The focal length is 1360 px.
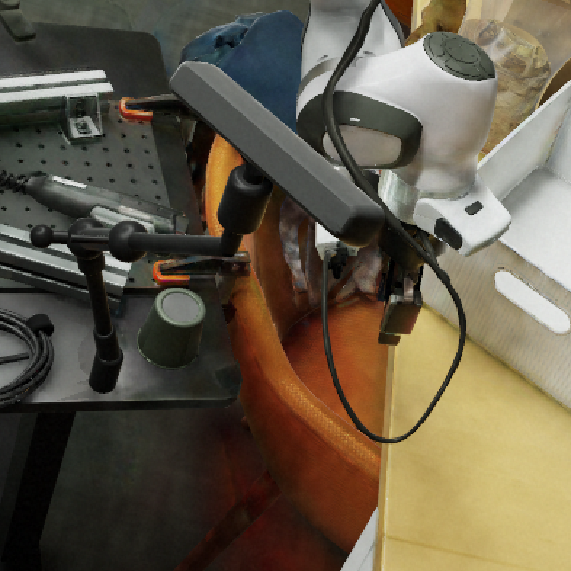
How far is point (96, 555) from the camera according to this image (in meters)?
2.140

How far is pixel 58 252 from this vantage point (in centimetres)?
143.3

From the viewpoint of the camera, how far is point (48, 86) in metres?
1.609

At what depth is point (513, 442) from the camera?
1.500 m

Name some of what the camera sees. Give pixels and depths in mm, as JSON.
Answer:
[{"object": "dark green cup", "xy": [182, 333], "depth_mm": 1399}, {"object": "white plastic bin", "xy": [528, 297], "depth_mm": 1657}]

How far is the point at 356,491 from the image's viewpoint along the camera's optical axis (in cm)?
159.7

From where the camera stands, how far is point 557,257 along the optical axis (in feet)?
5.644

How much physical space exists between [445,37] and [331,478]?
2.038 feet

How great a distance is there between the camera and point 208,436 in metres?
2.346

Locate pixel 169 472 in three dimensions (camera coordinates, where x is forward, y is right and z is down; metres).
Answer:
(2.276, -0.191, 0.309)

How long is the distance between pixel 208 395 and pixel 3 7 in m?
0.626

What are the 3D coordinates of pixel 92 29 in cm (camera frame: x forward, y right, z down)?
(176.8, -25.1, -33.2)

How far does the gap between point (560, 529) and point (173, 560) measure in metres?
0.886

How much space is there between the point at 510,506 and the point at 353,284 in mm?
598

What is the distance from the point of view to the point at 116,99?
1691 mm

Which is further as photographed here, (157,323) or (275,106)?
(275,106)

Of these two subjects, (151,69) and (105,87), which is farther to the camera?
(151,69)
